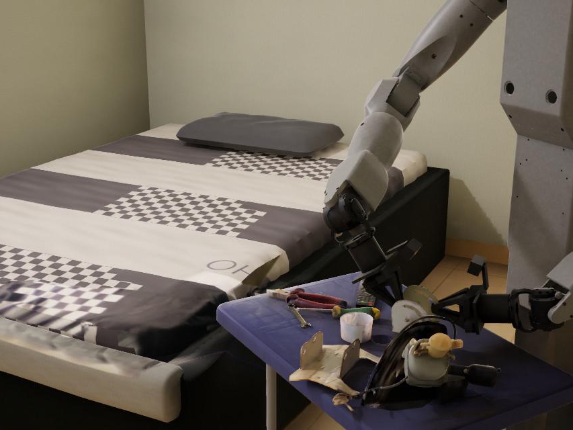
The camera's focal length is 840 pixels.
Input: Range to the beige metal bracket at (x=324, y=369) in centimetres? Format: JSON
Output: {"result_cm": 155}
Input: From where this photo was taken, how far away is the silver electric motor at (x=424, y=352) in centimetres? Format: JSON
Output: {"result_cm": 144}
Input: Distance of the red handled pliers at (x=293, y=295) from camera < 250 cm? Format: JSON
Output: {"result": true}
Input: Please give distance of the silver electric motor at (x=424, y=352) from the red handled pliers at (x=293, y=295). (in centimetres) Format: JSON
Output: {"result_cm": 48}
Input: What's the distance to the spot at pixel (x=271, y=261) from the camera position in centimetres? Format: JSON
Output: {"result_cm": 254}
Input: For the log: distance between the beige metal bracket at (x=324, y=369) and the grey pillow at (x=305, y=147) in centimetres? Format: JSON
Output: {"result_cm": 213}
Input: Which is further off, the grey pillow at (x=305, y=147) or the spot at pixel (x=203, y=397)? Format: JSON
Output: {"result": "grey pillow at (x=305, y=147)"}
